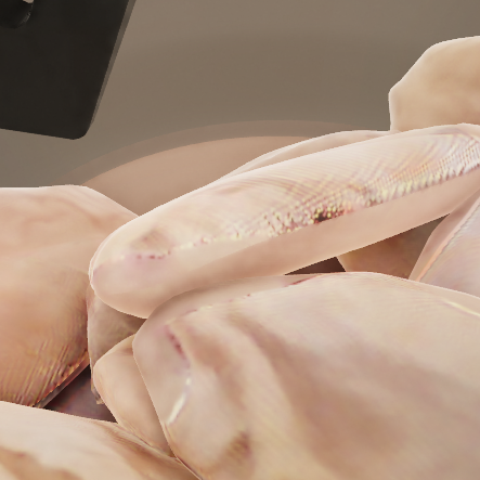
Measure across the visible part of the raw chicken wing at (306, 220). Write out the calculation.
True size ≈ 1.9 cm
Edge pixels: (287, 160), (319, 262)
Size in pixels = √((319 - 287)² + (262 - 160)²) = 107 px
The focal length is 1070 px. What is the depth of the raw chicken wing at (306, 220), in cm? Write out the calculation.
Distance from the camera = focal length · true size / size in pixels = 1070 · 1.9 / 107 = 19.0 cm
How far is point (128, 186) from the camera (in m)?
0.253
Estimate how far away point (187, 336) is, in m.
0.161
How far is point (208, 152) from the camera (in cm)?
26.2
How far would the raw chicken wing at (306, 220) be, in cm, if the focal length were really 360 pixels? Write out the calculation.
Distance from the camera = focal length · true size / size in pixels = 360 · 1.9 / 107 = 6.4 cm
